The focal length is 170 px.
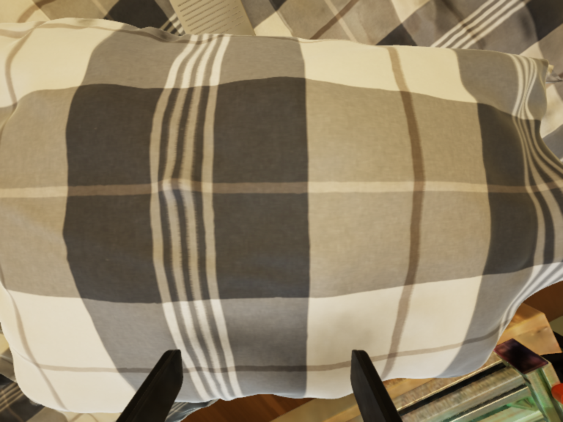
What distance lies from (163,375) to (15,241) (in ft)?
0.51

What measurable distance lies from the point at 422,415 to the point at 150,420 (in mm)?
419

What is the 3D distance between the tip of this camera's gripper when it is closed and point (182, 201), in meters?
0.10

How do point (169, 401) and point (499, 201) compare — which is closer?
point (169, 401)

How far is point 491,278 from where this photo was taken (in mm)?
147

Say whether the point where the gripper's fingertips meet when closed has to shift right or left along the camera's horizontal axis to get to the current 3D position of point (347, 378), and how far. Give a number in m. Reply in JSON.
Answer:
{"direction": "right", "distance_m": 0.065}

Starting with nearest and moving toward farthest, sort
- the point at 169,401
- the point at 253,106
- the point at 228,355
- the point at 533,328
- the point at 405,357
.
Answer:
the point at 169,401 < the point at 253,106 < the point at 228,355 < the point at 405,357 < the point at 533,328

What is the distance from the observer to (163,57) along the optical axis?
13.1cm

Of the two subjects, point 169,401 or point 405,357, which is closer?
point 169,401

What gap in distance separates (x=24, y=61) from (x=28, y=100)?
3.9 centimetres

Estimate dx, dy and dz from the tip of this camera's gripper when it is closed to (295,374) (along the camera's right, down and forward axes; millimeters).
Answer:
(19, 61, 44)

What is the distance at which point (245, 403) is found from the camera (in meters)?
1.20

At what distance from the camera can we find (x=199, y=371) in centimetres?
14.0

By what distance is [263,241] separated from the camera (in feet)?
0.35

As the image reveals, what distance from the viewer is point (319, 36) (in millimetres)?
294

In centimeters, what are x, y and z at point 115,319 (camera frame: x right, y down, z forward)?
(-11.7, 7.7, 11.8)

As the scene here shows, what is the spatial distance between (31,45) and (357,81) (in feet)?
0.86

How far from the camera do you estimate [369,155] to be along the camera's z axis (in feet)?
0.35

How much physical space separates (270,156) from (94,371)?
0.23 metres

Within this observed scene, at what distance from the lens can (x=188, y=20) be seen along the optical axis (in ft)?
0.90

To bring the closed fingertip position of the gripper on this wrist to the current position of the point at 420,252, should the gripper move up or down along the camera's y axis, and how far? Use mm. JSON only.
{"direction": "up", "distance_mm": 46}

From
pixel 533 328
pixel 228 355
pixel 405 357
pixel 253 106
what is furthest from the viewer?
pixel 533 328

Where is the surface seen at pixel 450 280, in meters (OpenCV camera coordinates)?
(0.135, 0.056, 0.133)

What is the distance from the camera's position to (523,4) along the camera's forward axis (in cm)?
26.6

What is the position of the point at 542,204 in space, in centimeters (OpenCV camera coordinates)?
(23.8, -0.6, 15.2)

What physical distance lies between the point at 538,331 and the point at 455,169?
0.40 m

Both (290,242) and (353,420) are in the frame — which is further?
(353,420)
